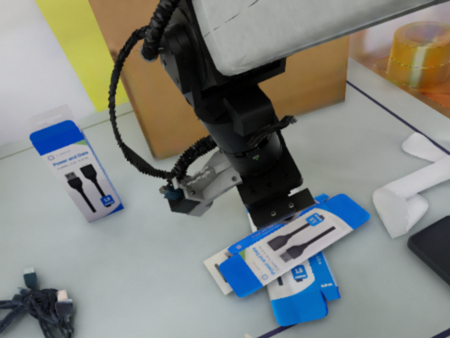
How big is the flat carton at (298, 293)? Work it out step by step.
Physical span ≈ 8.5 cm
Endpoints: (271, 305), (333, 279)
Apparent span = √((333 − 271)² + (305 − 279)²) = 67 px
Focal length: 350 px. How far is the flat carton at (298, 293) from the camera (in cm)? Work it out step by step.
Distance = focal length × physical span / apparent span = 350 × 8.5 / 67 = 44.4 cm
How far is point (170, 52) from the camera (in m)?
0.224
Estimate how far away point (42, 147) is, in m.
0.475
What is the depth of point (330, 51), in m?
0.616
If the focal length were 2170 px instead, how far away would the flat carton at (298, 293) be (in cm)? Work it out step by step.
Distance = focal length × physical span / apparent span = 2170 × 8.5 / 67 = 275.3 cm
